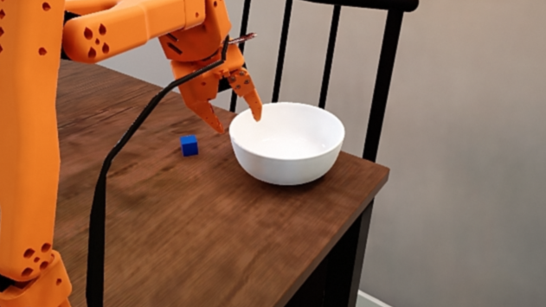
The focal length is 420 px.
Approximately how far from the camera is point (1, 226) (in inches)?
7.86

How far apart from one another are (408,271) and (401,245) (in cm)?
8.0

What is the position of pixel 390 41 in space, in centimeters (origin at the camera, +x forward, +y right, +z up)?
(61.9, 17.3, 16.4)

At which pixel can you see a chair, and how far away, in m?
(388,46), 0.621 m

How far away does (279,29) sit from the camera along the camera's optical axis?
3.109 feet

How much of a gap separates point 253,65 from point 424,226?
0.554m

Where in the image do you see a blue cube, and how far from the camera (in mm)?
[186, 145], 532 mm

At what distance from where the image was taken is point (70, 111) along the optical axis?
643mm

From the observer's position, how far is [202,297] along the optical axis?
1.172 ft

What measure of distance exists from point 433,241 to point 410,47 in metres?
0.444

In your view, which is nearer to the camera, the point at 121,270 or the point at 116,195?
the point at 121,270

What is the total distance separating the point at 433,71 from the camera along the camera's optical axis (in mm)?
787

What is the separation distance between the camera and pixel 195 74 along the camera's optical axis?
316 millimetres

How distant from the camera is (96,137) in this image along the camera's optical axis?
0.581 metres

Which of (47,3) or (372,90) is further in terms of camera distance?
(372,90)

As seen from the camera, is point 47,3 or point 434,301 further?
point 434,301

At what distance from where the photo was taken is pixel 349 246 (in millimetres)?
553

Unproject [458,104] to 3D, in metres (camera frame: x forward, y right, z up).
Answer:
(0.787, 0.346, 0.092)

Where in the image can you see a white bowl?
(296, 133)

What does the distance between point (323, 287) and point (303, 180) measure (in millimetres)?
341
